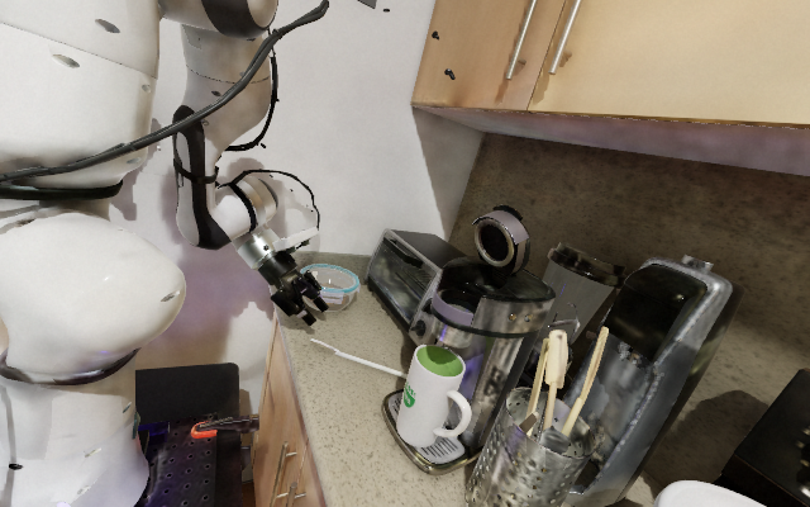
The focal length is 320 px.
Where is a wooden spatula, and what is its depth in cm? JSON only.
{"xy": [557, 378], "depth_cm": 47.9}
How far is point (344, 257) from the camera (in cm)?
102.1
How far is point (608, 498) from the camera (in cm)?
53.1
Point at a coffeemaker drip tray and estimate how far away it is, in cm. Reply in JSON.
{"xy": [433, 454], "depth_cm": 54.0}
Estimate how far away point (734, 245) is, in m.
0.552
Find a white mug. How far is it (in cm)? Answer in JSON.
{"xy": [419, 402], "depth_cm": 49.8}
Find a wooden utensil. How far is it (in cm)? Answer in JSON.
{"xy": [543, 352], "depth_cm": 48.4}
